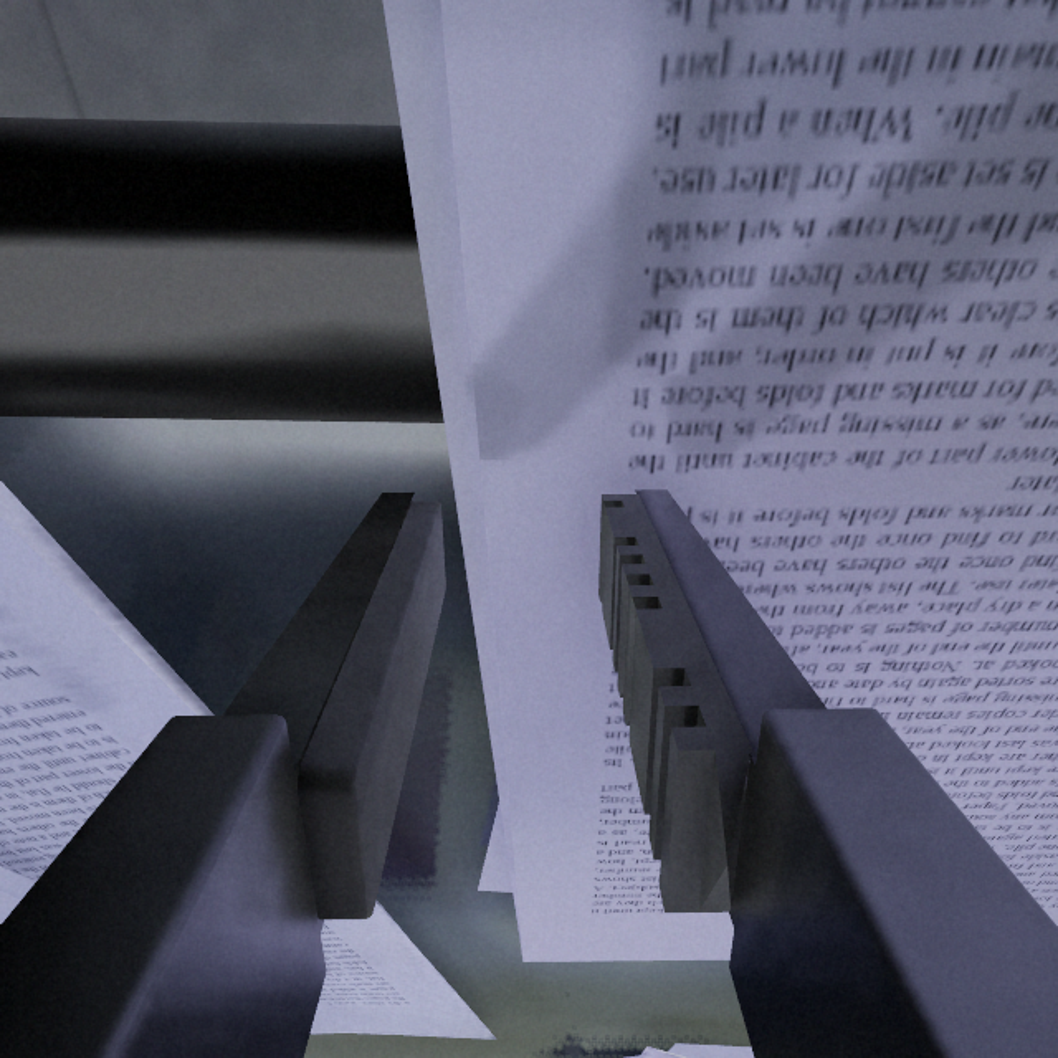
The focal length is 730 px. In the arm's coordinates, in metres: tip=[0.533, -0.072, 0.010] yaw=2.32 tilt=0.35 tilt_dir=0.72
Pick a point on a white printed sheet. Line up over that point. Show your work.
White printed sheet: pixel (495, 872)
Going straight down, the gripper lands at: (525, 457)
Gap right in the picture ≈ -0.010 m
Gap up in the picture ≈ -0.130 m
Picture right, in the arm's axes = (cos(yaw), sin(yaw)) = (cos(2.32), sin(2.32)) = (-0.681, 0.732)
Picture up, in the arm's axes = (-sin(yaw), cos(yaw)) = (-0.732, -0.681)
Move = gap right × picture right + gap up × picture up = -0.010 × (-0.681, 0.732) + (-0.130) × (-0.732, -0.681) = (0.102, 0.081) m
Goal = tip + move = (0.533, -0.072) + (0.102, 0.081) = (0.635, 0.009) m
Distance to move = √(0.102² + 0.081²) = 0.130 m
Lined up before moving (within 0.02 m)? 0.130 ≥ 0.02, so no
